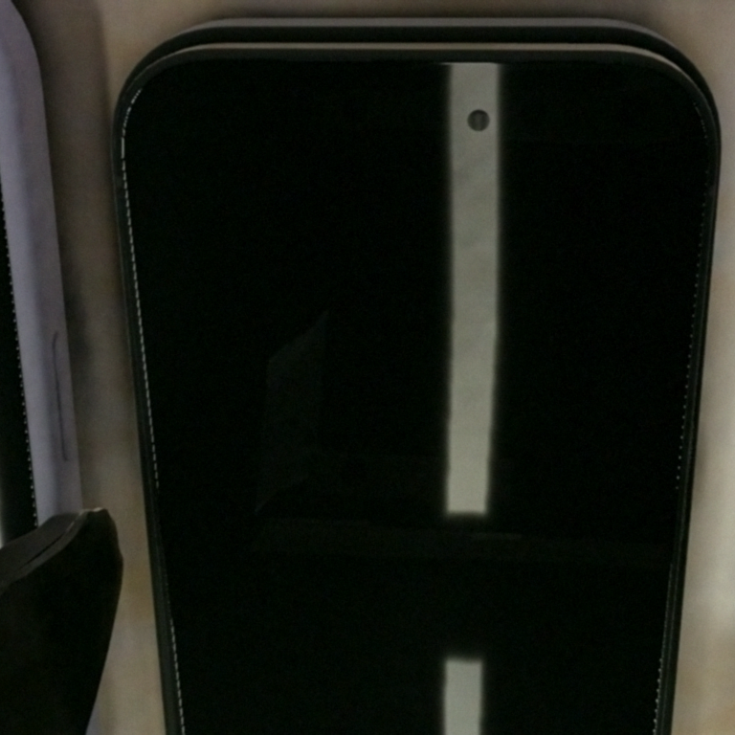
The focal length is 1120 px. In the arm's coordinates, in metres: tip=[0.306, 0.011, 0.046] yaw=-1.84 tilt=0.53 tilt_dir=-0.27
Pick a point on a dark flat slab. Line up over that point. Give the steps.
Dark flat slab: at (519, 396)
Spot straight below the gripper: (423, 482)
Gap right in the image ≈ 0.012 m
Gap up in the image ≈ 0.013 m
Image right, in the arm's axes = (cos(yaw), sin(yaw)) = (cos(-1.84), sin(-1.84)) = (-0.266, -0.964)
Image up, in the arm's axes = (-sin(yaw), cos(yaw)) = (0.964, -0.266)
Move = gap right × image right + gap up × image up = 0.012 × (-0.266, -0.964) + 0.013 × (0.964, -0.266) = (0.009, -0.015) m
New position = tip + move = (0.306, 0.011) + (0.009, -0.015) = (0.315, -0.004) m
Distance to move = √(0.009² + (-0.015)²) = 0.017 m
Lined up before moving (within 0.02 m)? 0.017 < 0.02, so yes
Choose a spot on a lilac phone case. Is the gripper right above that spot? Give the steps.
Lilac phone case: at (39, 312)
Spot straight below the gripper: (423, 482)
Gap right in the image ≈ -0.049 m
Gap up in the image ≈ 0.022 m
Image right, in the arm's axes = (cos(yaw), sin(yaw)) = (cos(-1.84), sin(-1.84)) = (-0.266, -0.964)
Image up, in the arm's axes = (-sin(yaw), cos(yaw)) = (0.964, -0.266)
Move = gap right × image right + gap up × image up = -0.049 × (-0.266, -0.964) + 0.022 × (0.964, -0.266) = (0.034, 0.041) m
New position = tip + move = (0.306, 0.011) + (0.034, 0.041) = (0.340, 0.052) m
Distance to move = √(0.034² + 0.041²) = 0.053 m
Lined up (within 0.02 m)? 0.053 ≥ 0.02, so no
